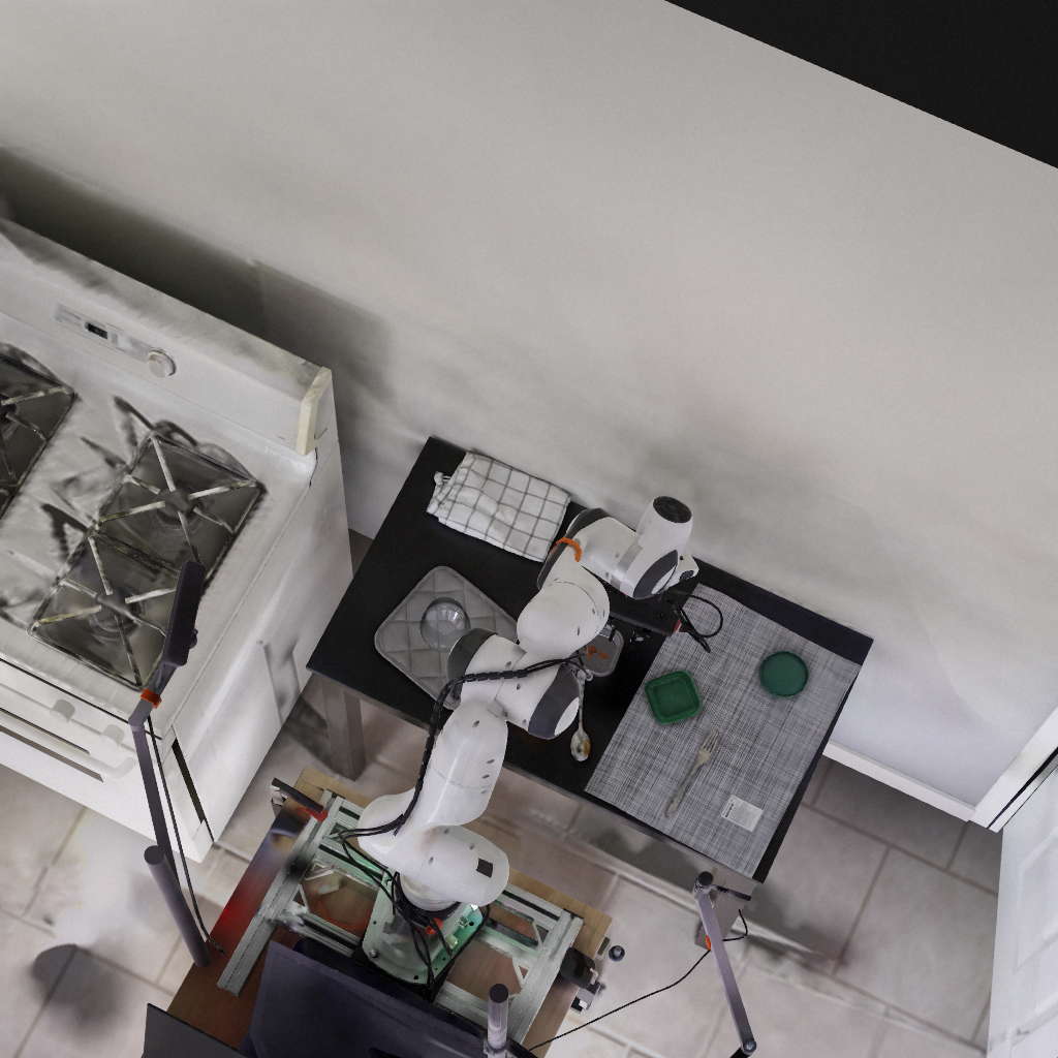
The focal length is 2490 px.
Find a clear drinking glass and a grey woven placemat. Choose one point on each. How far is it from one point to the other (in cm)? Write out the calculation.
Clear drinking glass: pixel (437, 628), depth ≈ 449.8 cm
Grey woven placemat: pixel (727, 805), depth ≈ 441.4 cm
Gap in the image plane ≈ 60.3 cm
Depth gap = 449.8 - 441.4 = 8.4 cm
Total distance = sqrt(gap in the image plane^2 + depth gap^2) = sqrt(60.3^2 + 8.4^2) = 60.9 cm
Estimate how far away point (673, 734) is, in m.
4.458
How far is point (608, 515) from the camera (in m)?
4.170
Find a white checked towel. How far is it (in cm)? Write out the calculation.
Position in the image: (516, 522)
Edge pixels: (434, 477), (558, 528)
Size in the image = sqrt((558 - 434)^2 + (528 - 477)^2) = 134 px
True size ≈ 25.2 cm
Distance = focal length * true size / size in the image = 2490 * 25.2 / 134 = 468.3 cm
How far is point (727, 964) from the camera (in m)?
3.884
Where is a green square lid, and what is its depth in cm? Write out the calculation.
Position in the image: (662, 695)
Edge pixels: (650, 705), (696, 689)
Size in the image = sqrt((696 - 650)^2 + (705 - 689)^2) = 49 px
True size ≈ 8.8 cm
Distance = focal length * true size / size in the image = 2490 * 8.8 / 49 = 447.2 cm
